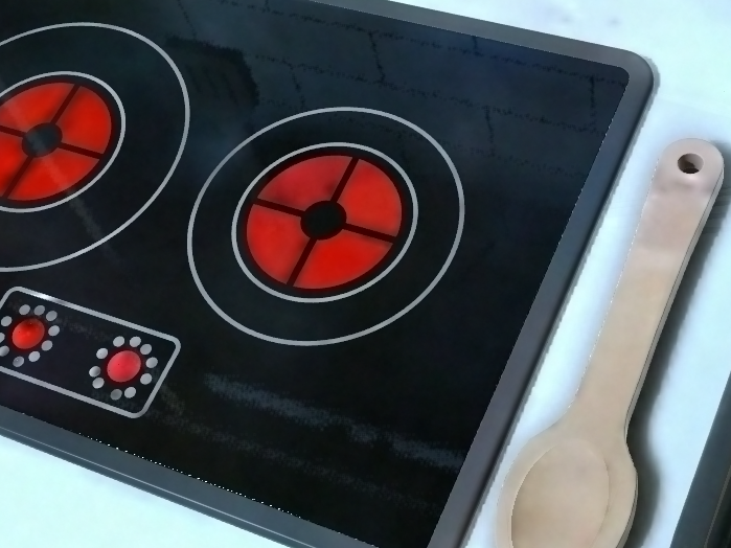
What's farther from the viewpoint: the spot at pixel (555, 56) or the wooden spoon located at (587, 501)?
Answer:
the spot at pixel (555, 56)
how far away is the spot at pixel (555, 263) from the camera in this shot
Roughly is fine. Spell it out.
Answer:
forty-one centimetres
What's the camera depth reading for the spot at pixel (541, 205)? Roughly is fine. Spell it out.
Answer:
forty-three centimetres
